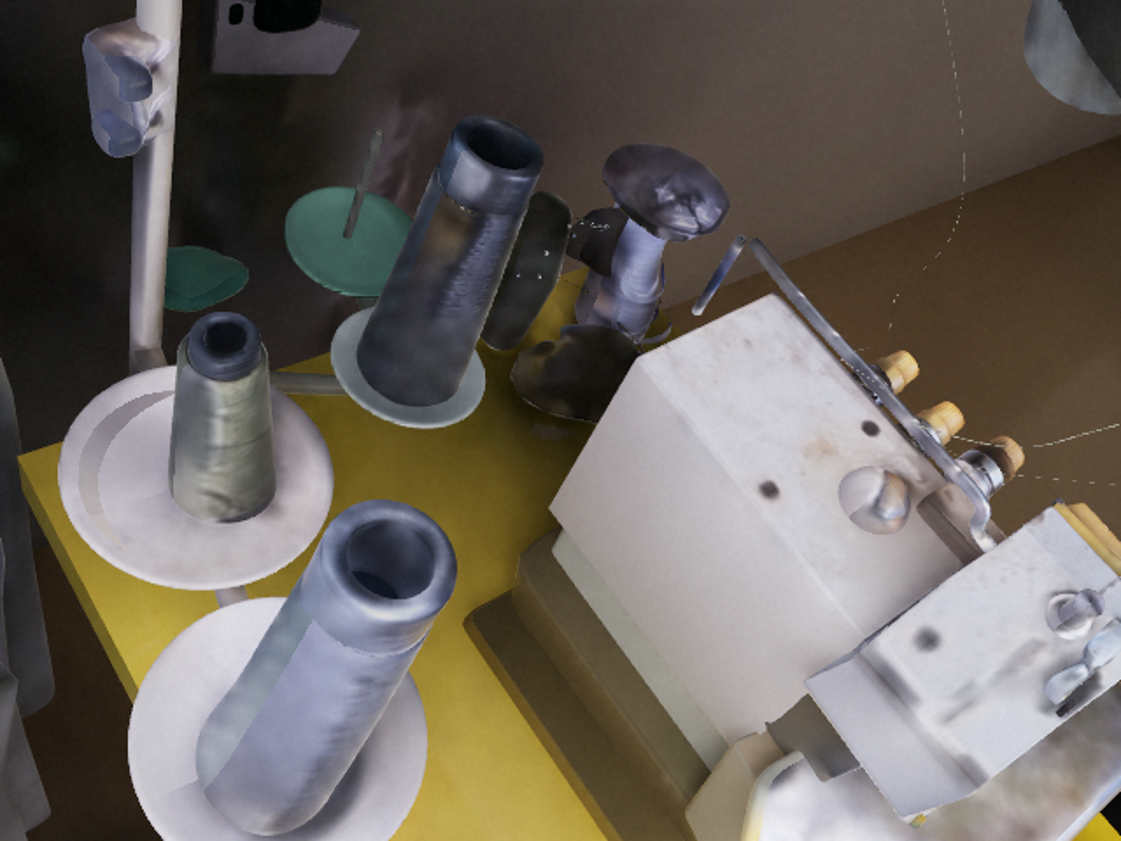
Query: For my lab report, what is the width of the olive green thread cone @ <219, 363>, in mm? Number only.
Result: 42
Query: What is the direct line distance between the tall blue-grey thread cone @ <256, 756> and the olive green thread cone @ <219, 363>, in mm? Number only.
Result: 152
Query: 23 mm wide hole, the dark thread cone @ <433, 312> pass or not
(Y/N)
Result: N
Query: Determine the physical width of the tall blue-grey thread cone @ <256, 756>. Report lengths in mm. Number only.
Result: 48
Query: Which of the dark thread cone @ <433, 312> and the olive green thread cone @ <219, 363> is at the greater distance from the camera?
Result: dark thread cone
Query: For this image, determine the depth of the tall blue-grey thread cone @ <256, 756>. Report lengths in mm. Number only.
Result: 386
